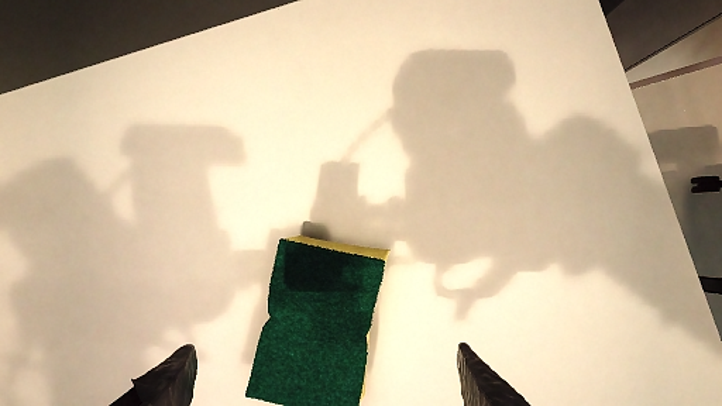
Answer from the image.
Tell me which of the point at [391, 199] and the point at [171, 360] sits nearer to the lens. the point at [171, 360]
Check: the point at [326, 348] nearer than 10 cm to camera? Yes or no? no
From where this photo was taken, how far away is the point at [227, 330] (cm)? 20.4 cm
